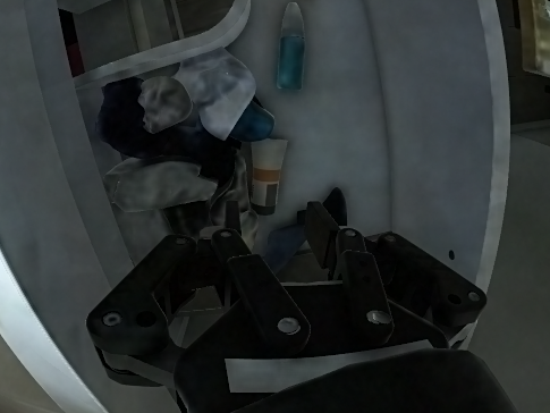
Estimate how far the dark sock near <203, 145> lies from the white cloth near <235, 90> in the physical scene. (in cm) No need to be exact. Answer: roughly 7 centimetres
Depth estimate for the dark sock near <203, 145>, please. (in cm) No need to be exact. Answer: That's 30 centimetres.
Distance of the white cloth near <235, 90> from the lens in cm? No need to be exact. Answer: The white cloth near <235, 90> sits about 26 centimetres away.
From this vantage point, how far off is the dark cloth near <124, 108> in cm? No need to be exact. Answer: I'd estimate 26 centimetres.
How far does the spot at pixel <219, 236> sit from the dark cloth near <124, 108> in cm? No need to be exact. Answer: About 22 centimetres, straight-line.
The spot at pixel <183, 101> and the spot at pixel <464, 35>: which one is nearer to the camera? Answer: The spot at pixel <464, 35> is nearer the lens.
How far away from the viewer does the spot at pixel <191, 330> sit in cm? No need to be exact. Answer: About 38 centimetres from the camera.
Estimate the distance from the camera to the spot at pixel <388, 323>. (in cm) No need to be exact. Answer: That's 8 centimetres.
